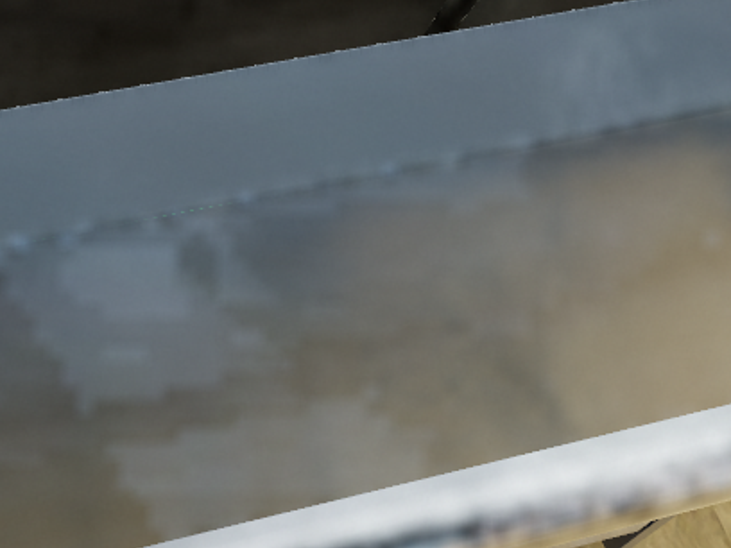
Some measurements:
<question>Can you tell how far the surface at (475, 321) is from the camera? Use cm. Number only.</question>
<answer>13</answer>
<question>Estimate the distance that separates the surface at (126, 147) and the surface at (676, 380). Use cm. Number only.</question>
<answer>14</answer>
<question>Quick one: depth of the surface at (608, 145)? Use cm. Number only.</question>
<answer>10</answer>
